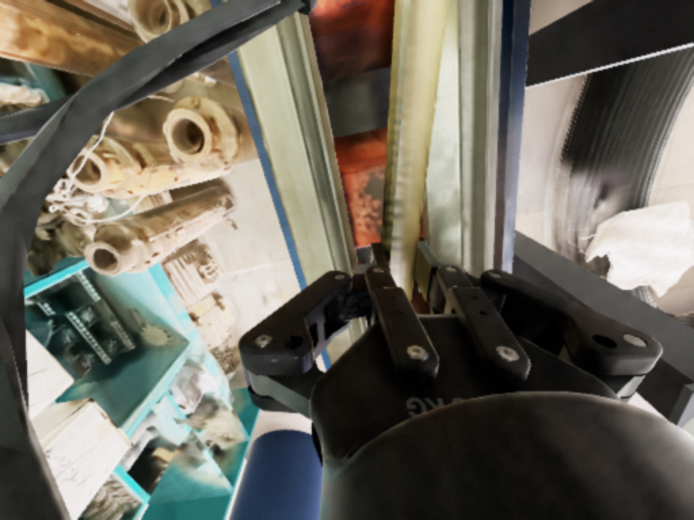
Question: How far would I have to move to get from pixel <685, 29> to the light colored rod at pixel <415, 50> in a straight line? Use centimetres.
Answer: Approximately 57.0 centimeters

Question: Between the light colored rod at pixel <415, 50> and the white sack at pixel <655, 232>, how much farther out is the latter? Use centimetres.
Answer: Approximately 80.7 centimeters

Question: Find the distance between pixel <556, 190> and the camera. Use centimetres.
Answer: Approximately 102.1 centimeters

Question: ok so pixel <366, 10> and pixel <26, 442>, which one is further away from the camera in this shot
Answer: Pixel <366, 10>

Question: What distance is there between pixel <556, 190> and the white sack at pixel <655, 232>? Use centimetres.
Answer: Approximately 32.8 centimeters

Question: Along the viewing direction, how far away is pixel <494, 392>? Use centimetres.
Answer: Approximately 7.1 centimeters

Question: Which is the more distant of pixel <208, 260> and pixel <491, 65>?
Answer: Pixel <208, 260>

Question: Please verify whether the lens is less than 20 centimeters from pixel <685, 29>. Yes or no?
Answer: No

